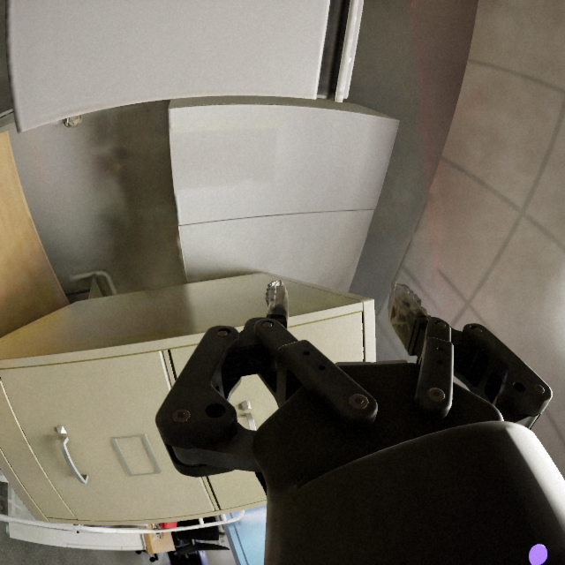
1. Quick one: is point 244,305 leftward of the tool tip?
Yep
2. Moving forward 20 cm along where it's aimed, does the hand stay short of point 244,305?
Yep
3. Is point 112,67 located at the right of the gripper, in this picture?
Nope
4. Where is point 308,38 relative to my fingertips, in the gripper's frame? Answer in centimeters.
Left 1.4 cm, then up 19.9 cm, then forward 7.2 cm
